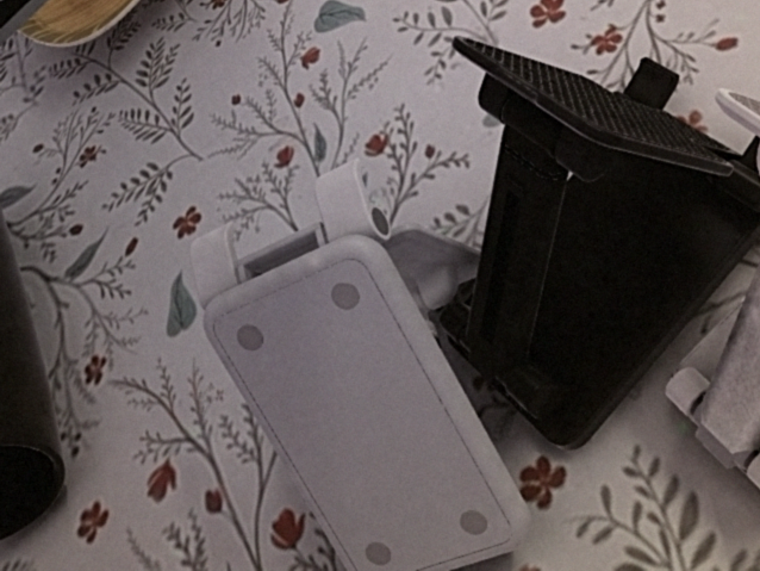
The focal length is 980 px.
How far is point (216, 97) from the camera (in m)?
0.510
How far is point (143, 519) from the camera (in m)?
0.409
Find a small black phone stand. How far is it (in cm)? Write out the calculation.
Location: (535, 333)
Edge pixels: (444, 330), (666, 67)
Size in the image = √((666 - 444)² + (330 - 67)²) = 344 px
Actual size ≈ 12.1 cm
Distance from the camera = focal length × actual size / size in the image = 980 × 12.1 / 344 = 34.5 cm
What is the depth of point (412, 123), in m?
0.429
